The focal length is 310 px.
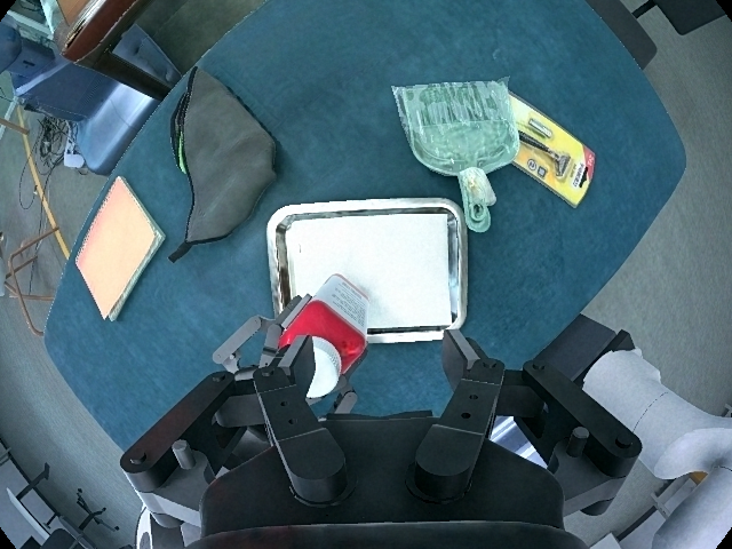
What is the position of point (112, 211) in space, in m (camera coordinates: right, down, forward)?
(-0.428, -0.107, 0.386)

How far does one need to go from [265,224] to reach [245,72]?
0.236 meters

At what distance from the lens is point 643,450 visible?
247 mm

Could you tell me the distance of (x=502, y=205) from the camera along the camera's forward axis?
1.260 feet

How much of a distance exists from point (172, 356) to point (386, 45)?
59.4 cm

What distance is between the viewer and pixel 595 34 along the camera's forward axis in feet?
1.043

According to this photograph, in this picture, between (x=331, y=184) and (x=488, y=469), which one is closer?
(x=488, y=469)

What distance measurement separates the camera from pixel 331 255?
0.398 metres

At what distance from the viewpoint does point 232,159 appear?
0.349 meters

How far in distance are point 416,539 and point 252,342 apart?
450 millimetres

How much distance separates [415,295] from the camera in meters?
0.402

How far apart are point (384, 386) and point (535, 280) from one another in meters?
0.272

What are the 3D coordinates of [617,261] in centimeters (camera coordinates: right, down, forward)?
(41.8, -2.2, 39.1)

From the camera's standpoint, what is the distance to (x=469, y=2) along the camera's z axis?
0.326m

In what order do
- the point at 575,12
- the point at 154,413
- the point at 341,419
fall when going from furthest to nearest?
1. the point at 154,413
2. the point at 575,12
3. the point at 341,419

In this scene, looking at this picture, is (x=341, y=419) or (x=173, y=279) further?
(x=173, y=279)

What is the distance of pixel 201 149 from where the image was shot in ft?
1.147

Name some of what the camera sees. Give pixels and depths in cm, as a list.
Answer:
- spiral notebook [117, 269]: 39.9 cm
- green dustpan [447, 140]: 33.9 cm
- yellow razor package [548, 153]: 36.3 cm
- steel tray [285, 249]: 39.9 cm
- gray cloth pouch [205, 138]: 34.9 cm
